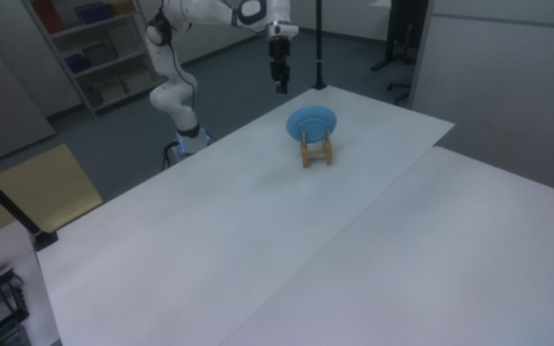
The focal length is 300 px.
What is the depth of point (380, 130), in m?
1.38
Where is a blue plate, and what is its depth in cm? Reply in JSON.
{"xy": [313, 129], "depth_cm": 114.4}
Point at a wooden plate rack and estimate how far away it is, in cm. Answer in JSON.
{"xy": [328, 149], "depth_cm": 118.2}
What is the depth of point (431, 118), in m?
1.39
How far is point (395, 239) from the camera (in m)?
0.93
